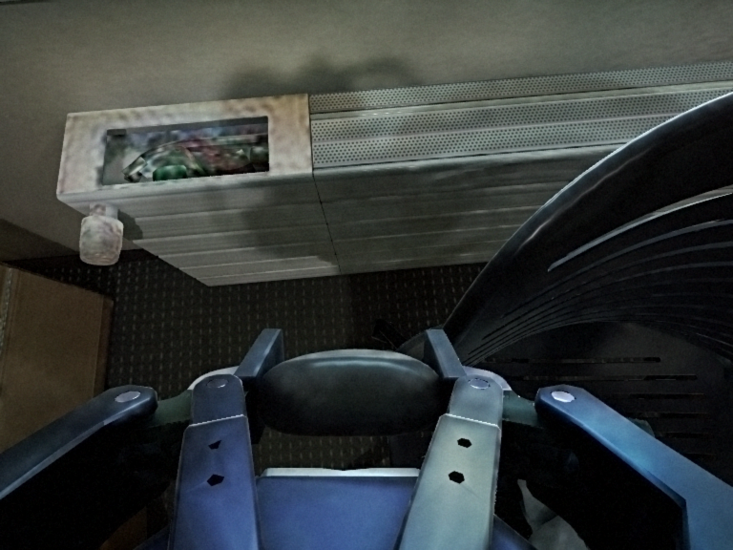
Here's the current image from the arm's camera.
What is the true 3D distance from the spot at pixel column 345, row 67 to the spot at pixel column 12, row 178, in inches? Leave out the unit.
23.1
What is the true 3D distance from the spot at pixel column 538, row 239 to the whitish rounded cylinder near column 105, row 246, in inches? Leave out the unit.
19.2
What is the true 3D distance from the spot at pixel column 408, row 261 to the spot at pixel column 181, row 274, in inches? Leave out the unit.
25.2
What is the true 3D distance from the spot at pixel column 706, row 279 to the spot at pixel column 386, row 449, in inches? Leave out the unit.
31.4
